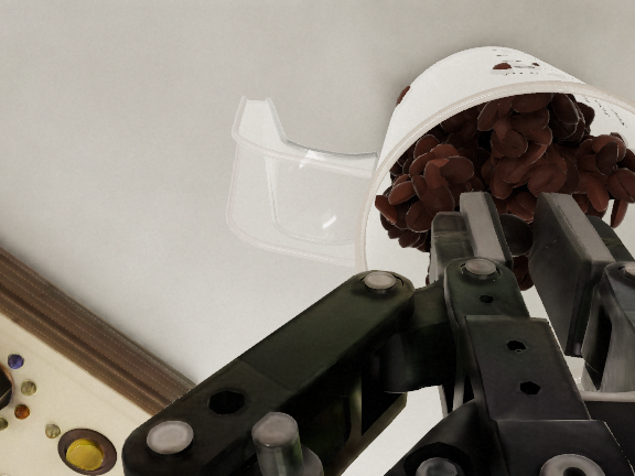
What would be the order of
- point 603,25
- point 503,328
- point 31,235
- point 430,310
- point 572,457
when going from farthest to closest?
1. point 31,235
2. point 603,25
3. point 430,310
4. point 503,328
5. point 572,457

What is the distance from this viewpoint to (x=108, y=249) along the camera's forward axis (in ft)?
0.898

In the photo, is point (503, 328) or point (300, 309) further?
point (300, 309)

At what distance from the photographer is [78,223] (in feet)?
0.886

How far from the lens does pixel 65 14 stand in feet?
0.779

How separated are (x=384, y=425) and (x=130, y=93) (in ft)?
0.556

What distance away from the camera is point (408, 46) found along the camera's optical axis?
9.13 inches

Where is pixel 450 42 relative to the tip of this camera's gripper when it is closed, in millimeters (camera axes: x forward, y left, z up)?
(63, 2, 63)

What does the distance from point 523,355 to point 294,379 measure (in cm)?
3.1

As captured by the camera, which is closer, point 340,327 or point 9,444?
point 340,327

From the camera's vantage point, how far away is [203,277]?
0.275m

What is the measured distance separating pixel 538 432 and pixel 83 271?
0.770ft

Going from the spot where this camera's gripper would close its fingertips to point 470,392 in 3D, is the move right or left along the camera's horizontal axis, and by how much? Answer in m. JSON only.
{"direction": "left", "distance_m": 0.024}

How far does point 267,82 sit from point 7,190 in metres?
0.109

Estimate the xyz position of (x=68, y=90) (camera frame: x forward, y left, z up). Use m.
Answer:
(0.248, 0.088, 0.052)

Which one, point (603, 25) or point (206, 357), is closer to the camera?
point (603, 25)

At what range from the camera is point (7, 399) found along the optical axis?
26.8 cm

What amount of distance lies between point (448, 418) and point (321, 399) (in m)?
0.018

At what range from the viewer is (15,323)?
0.837 ft

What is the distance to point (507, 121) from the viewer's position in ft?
0.592

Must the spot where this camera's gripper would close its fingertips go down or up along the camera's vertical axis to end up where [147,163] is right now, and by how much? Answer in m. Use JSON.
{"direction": "up", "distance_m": 0.026}

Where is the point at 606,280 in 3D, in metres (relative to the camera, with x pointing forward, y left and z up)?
(0.121, -0.051, -0.007)

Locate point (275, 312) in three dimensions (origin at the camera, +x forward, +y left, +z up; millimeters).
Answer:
(279, 17, -30)

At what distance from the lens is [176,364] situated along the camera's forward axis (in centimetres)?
29.4

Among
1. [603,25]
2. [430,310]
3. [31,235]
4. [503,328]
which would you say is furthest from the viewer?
[31,235]

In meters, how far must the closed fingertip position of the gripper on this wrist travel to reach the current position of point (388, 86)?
0.089
